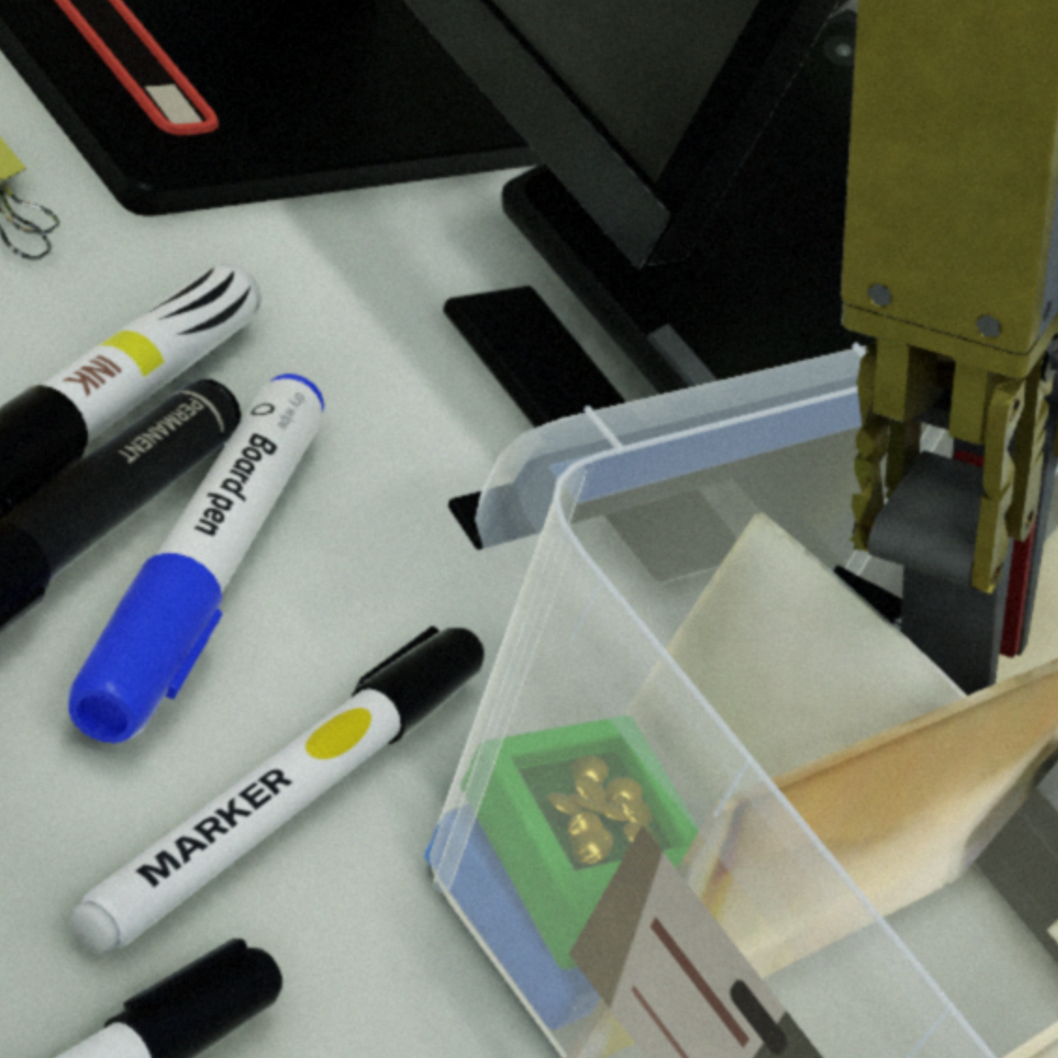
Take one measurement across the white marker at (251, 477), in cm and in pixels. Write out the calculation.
Physical span ≈ 1.8 cm
Endpoints: (217, 458), (280, 494)
Span in pixels = √((280 − 217)² + (494 − 458)²) = 73 px
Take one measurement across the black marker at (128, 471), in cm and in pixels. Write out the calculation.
Physical span ≈ 1.8 cm
Endpoints: (106, 442), (151, 500)
Span in pixels = √((151 − 106)² + (500 − 442)²) = 73 px
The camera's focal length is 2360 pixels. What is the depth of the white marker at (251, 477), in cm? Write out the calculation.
Depth = focal length × physical span ÷ span in pixels = 2360 × 1.8 ÷ 73 = 58.2 cm
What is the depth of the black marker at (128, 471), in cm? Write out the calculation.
Depth = focal length × physical span ÷ span in pixels = 2360 × 1.8 ÷ 73 = 58.2 cm
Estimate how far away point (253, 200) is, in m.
0.693
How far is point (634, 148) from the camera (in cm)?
59.5
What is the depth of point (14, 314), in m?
0.618
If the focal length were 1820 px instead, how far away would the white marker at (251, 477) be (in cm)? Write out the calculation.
Depth = focal length × physical span ÷ span in pixels = 1820 × 1.8 ÷ 73 = 44.9 cm
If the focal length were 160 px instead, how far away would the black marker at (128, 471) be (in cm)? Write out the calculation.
Depth = focal length × physical span ÷ span in pixels = 160 × 1.8 ÷ 73 = 3.9 cm
